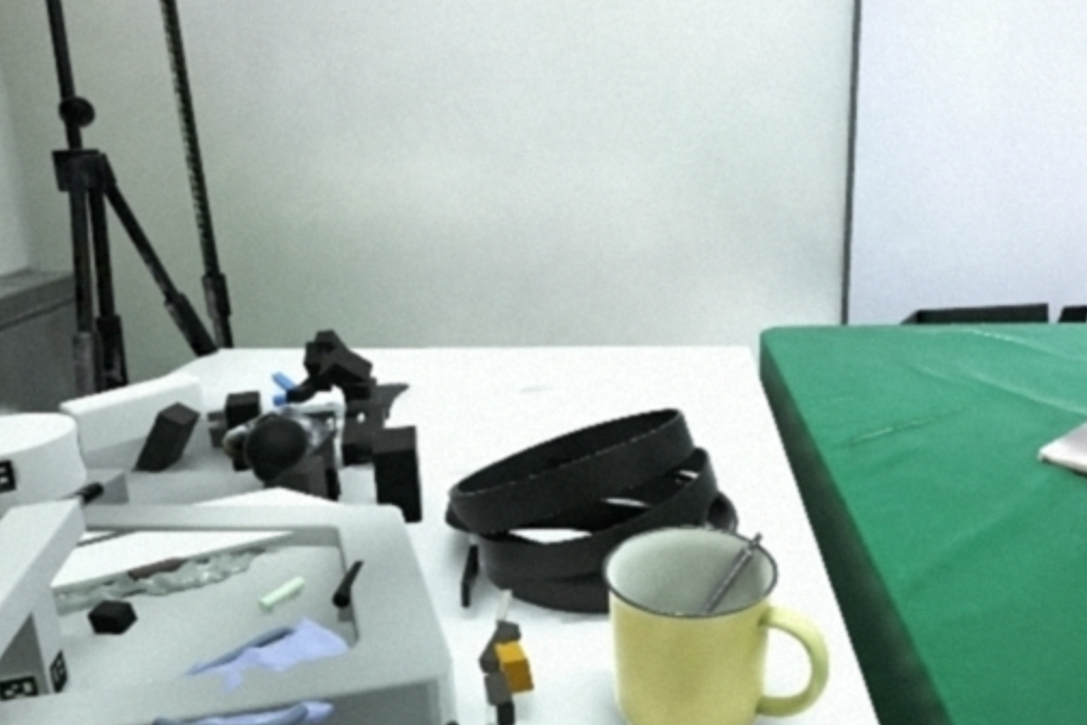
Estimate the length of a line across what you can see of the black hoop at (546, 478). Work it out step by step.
Physical size ≈ 18.2 cm
Edges: (454, 511), (688, 429)
Size in the image = √((688 - 454)² + (511 - 429)²) = 248 px
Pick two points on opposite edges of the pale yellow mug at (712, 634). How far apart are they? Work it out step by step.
Physical size ≈ 10.8 cm
Edges: (613, 645), (815, 624)
Size in the image = √((815 - 613)² + (645 - 624)²) = 203 px
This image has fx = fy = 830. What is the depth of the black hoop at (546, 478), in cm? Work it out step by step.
Depth = focal length × physical size / size in the image = 830 × 18.2 / 248 = 60.9 cm
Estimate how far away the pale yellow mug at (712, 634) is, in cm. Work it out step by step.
Depth = focal length × physical size / size in the image = 830 × 10.8 / 203 = 44.2 cm
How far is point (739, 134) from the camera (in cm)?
189.6
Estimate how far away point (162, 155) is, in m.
1.718
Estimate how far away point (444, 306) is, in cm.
188.4
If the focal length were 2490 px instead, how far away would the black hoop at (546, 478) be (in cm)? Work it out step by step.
Depth = focal length × physical size / size in the image = 2490 × 18.2 / 248 = 182.7 cm
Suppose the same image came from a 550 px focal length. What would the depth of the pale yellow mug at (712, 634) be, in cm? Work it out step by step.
Depth = focal length × physical size / size in the image = 550 × 10.8 / 203 = 29.3 cm
